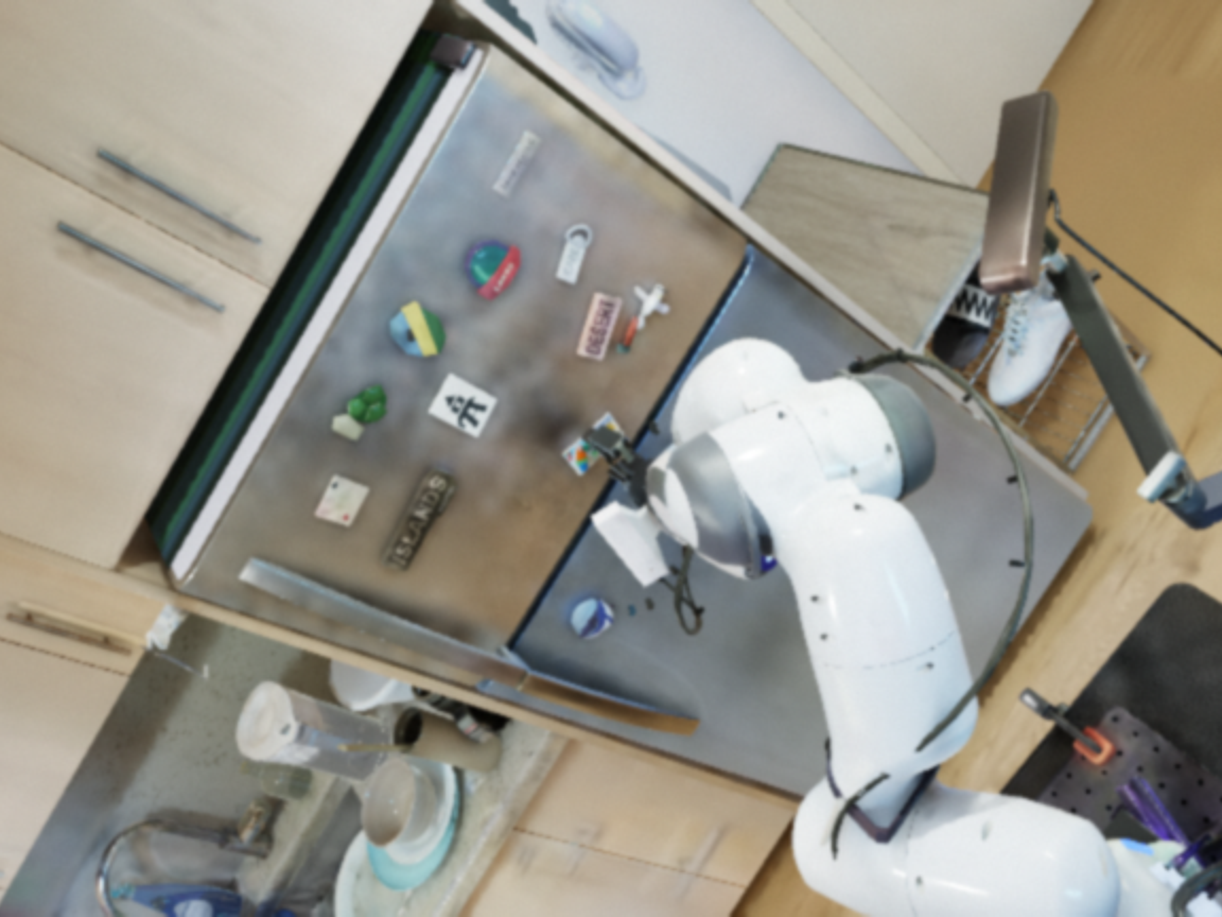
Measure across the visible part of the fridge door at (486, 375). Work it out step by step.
Physical span: about 74.4 cm
Edges: (334, 640), (620, 142)
Apparent span = sqrt((620 - 334)^2 + (640 - 142)^2) = 574 px
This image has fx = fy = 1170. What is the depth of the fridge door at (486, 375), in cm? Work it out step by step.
Distance from the camera = focal length * physical span / apparent span = 1170 * 74.4 / 574 = 151.7 cm
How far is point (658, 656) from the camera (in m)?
1.858
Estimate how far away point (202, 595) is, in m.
1.450
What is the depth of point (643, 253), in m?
1.546
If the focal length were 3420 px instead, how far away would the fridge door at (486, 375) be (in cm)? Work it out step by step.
Distance from the camera = focal length * physical span / apparent span = 3420 * 74.4 / 574 = 443.3 cm
